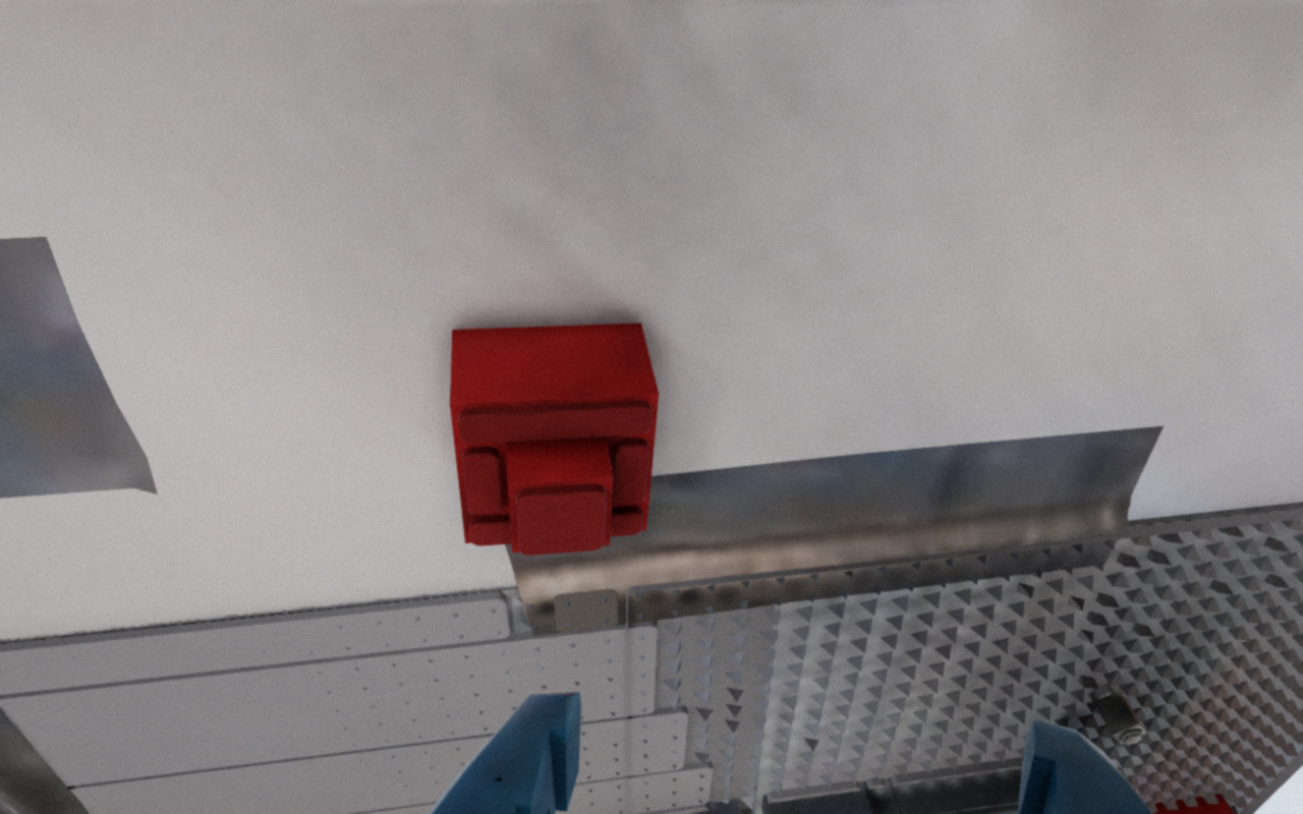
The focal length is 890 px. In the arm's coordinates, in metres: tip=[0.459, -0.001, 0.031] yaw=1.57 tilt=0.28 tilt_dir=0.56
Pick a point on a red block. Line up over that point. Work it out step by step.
Red block: at (529, 424)
Where the gripper would land: (621, 306)
Gap right in the picture ≈ -0.017 m
Gap up in the picture ≈ -0.005 m
Picture right, in the arm's axes = (cos(yaw), sin(yaw)) = (cos(1.57), sin(1.57)) = (0.001, 1.000)
Picture up, in the arm's axes = (-sin(yaw), cos(yaw)) = (-1.000, 0.001)
Move = gap right · picture right + gap up · picture up = -0.017 · (0.001, 1.000) + (-0.005) · (-1.000, 0.001) = (0.005, -0.017) m
Target = tip + move = (0.459, -0.001) + (0.005, -0.017) = (0.464, -0.018) m
Length of the move = √(0.005² + (-0.017)²) = 0.018 m
Already lined up (within 0.02 m)? 0.018 < 0.02, so yes
